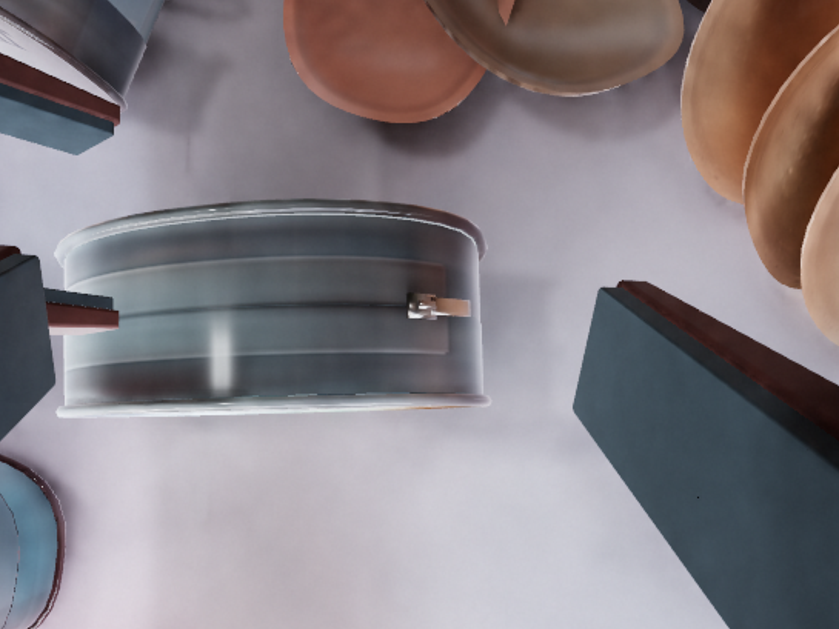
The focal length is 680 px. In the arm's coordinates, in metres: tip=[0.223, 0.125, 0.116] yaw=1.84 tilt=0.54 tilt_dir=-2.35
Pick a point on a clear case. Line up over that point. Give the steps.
Clear case: at (367, 334)
Going straight down, the gripper lands at: (418, 366)
Gap right in the image: about -0.014 m
Gap up in the image: about 0.009 m
Image right, in the arm's axes = (cos(yaw), sin(yaw)) = (cos(1.84), sin(1.84)) = (-0.266, 0.964)
Image up, in the arm's axes = (-sin(yaw), cos(yaw)) = (-0.964, -0.266)
Move = gap right * image right + gap up * image up = -0.014 * (-0.266, 0.964) + 0.009 * (-0.964, -0.266) = (-0.005, -0.016) m
New position = tip + move = (0.223, 0.125) + (-0.005, -0.016) = (0.218, 0.109) m
Distance to move = sqrt((-0.005)^2 + (-0.016)^2) = 0.017 m
Already lined up (within 0.02 m)? 0.017 < 0.02, so yes
